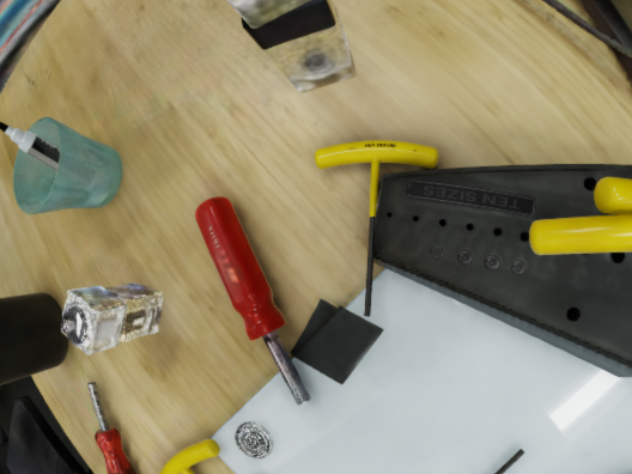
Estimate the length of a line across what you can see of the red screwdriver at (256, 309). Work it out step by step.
Actual span ~ 15.2 cm
Edge pixels: (206, 200), (301, 404)
Span in pixels = sqrt((301 - 206)**2 + (404 - 200)**2) = 225 px
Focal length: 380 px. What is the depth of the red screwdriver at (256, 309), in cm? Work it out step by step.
Depth = focal length * actual span / span in pixels = 380 * 15.2 / 225 = 25.7 cm
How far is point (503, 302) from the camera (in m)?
0.20
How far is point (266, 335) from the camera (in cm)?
24.5
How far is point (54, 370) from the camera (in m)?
0.32
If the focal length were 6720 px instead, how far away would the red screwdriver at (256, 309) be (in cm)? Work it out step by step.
Depth = focal length * actual span / span in pixels = 6720 * 15.2 / 225 = 454.0 cm
